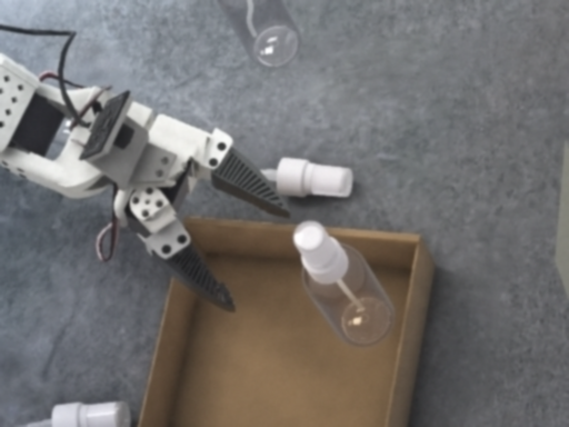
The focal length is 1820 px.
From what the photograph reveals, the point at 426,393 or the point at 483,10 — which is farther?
the point at 483,10

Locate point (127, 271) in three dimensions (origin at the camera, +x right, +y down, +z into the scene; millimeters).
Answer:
(-101, 38, 1175)

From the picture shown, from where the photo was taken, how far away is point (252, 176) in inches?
41.99

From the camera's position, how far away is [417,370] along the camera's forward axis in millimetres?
1095

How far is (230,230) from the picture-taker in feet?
3.666

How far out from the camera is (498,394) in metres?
1.076

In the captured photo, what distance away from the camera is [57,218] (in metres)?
1.205

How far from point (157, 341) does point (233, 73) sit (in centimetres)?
19.1

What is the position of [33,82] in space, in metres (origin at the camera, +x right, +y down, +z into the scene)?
(-0.146, -0.076, 1.063)

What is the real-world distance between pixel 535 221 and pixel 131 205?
25.0 cm

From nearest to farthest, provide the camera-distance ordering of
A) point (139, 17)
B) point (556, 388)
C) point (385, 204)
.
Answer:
point (556, 388)
point (385, 204)
point (139, 17)

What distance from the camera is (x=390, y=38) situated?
119.2cm

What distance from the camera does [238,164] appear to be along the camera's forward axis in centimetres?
107.4

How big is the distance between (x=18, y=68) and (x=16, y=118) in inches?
1.14

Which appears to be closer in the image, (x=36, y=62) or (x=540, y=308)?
(x=540, y=308)

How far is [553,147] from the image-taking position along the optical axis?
113.0 centimetres

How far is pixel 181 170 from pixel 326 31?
19.8 centimetres
